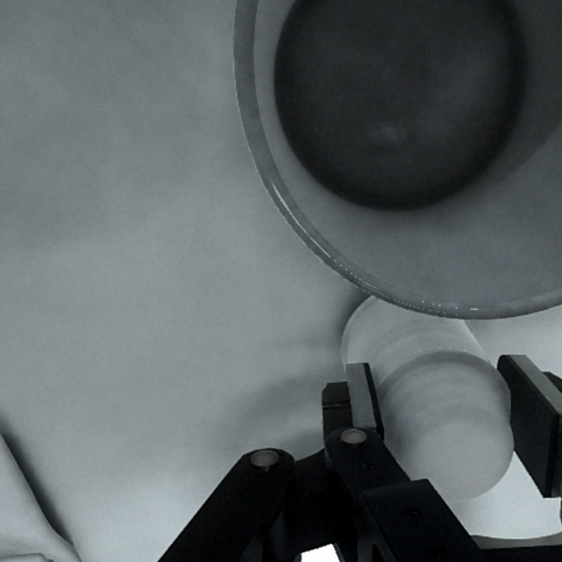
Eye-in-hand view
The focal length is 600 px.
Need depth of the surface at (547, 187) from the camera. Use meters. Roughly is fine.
approximately 0.14 meters
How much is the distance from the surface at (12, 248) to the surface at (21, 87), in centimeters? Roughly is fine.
approximately 5 centimeters
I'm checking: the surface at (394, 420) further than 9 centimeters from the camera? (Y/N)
Y
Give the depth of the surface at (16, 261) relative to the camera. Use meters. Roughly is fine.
approximately 0.20 meters
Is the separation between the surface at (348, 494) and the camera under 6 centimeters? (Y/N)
N
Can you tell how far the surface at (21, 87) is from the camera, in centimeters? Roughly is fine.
approximately 19 centimeters
